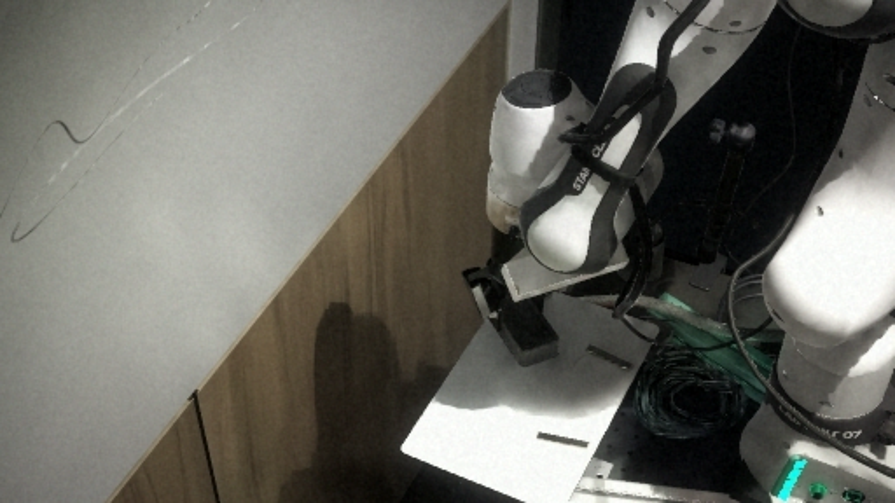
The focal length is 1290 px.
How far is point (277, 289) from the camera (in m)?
1.685
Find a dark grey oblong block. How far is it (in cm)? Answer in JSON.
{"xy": [542, 346], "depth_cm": 148.7}
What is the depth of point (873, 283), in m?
1.107
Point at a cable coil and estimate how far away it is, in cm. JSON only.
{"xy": [652, 374], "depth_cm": 157.1}
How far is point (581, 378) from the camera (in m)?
1.516
